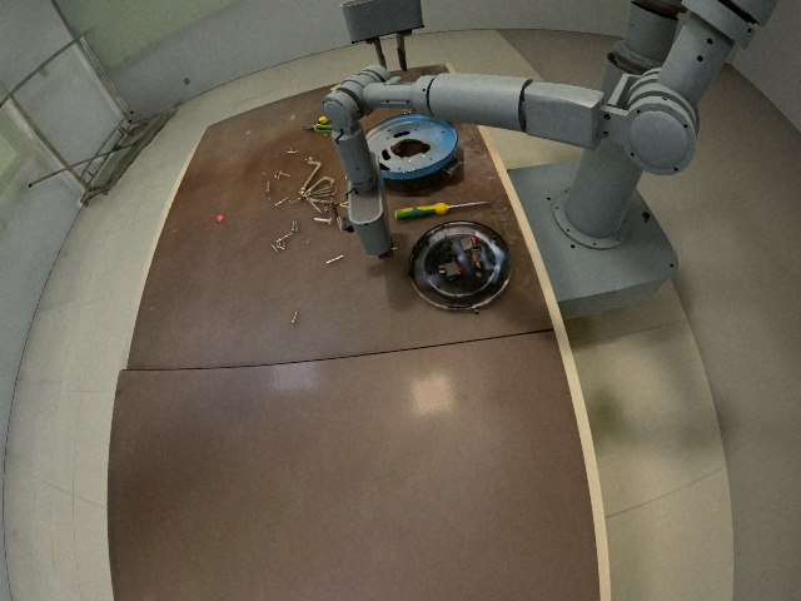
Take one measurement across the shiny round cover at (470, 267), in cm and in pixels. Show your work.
Real size: about 19.6 cm
Edges: (410, 255), (510, 275)
Apparent size = sqrt((510 - 410)^2 + (275 - 255)^2) = 102 px
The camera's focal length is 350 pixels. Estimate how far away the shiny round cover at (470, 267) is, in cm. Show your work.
Depth = focal length * real size / apparent size = 350 * 19.6 / 102 = 67.3 cm
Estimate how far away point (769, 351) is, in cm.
89.0
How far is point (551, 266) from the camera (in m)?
0.862
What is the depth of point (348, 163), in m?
0.433
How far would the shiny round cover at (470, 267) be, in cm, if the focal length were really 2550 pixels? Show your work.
Depth = focal length * real size / apparent size = 2550 * 19.6 / 102 = 490.0 cm
